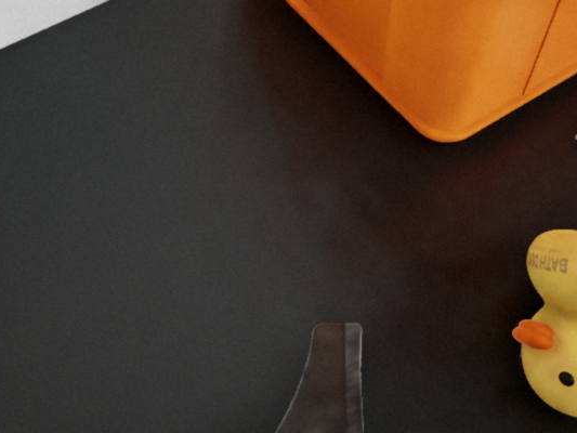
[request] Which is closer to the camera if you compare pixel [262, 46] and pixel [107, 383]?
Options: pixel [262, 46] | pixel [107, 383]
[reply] pixel [107, 383]
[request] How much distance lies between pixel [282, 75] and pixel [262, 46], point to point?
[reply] 16 mm
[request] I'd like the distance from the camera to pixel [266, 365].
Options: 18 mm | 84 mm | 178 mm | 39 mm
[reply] 178 mm
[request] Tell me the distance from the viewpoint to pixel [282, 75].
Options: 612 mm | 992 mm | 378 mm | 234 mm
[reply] 234 mm
